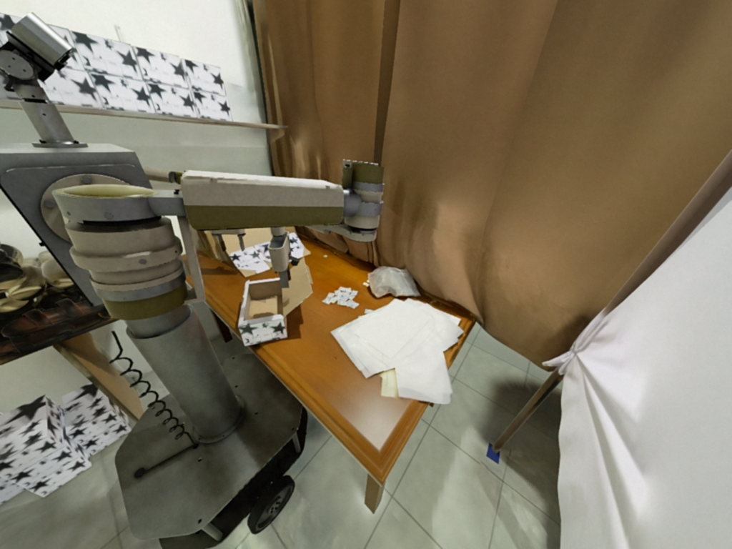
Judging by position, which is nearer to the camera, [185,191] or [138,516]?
[185,191]

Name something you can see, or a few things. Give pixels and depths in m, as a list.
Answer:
- star print box (211, 83): 1.007 m
- brown black sandal (46, 322): 0.768 m
- open cardboard box (267, 322): 0.790 m
- star print boxes (93, 444): 1.109 m

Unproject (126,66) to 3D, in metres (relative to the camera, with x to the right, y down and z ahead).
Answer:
(-0.872, -0.757, 0.815)

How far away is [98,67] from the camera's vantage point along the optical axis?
0.773 m

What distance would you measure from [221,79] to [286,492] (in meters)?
1.881

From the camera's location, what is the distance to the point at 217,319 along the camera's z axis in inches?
64.09

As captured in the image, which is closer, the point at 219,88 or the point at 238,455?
the point at 238,455

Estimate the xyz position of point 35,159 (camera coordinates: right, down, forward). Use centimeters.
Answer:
(-50.1, -17.4, 33.9)

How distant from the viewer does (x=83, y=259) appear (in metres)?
0.238

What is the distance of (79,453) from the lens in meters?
1.059

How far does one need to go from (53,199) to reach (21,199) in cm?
2.9

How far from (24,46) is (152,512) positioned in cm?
118.8

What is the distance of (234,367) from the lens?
3.844 ft

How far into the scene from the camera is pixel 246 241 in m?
1.333

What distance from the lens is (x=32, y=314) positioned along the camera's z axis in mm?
765

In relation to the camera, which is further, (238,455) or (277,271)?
(238,455)

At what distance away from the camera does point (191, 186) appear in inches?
10.32

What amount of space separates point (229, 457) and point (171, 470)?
0.615 ft
